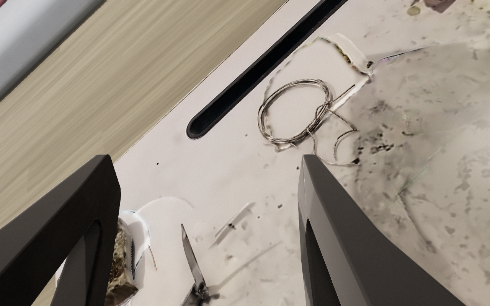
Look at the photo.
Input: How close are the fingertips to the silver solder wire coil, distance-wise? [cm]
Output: 14.8
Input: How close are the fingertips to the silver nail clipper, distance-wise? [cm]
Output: 13.9
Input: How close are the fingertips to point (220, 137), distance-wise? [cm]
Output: 18.6
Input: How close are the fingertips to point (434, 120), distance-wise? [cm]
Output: 14.6
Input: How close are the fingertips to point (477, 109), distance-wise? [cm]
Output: 15.2
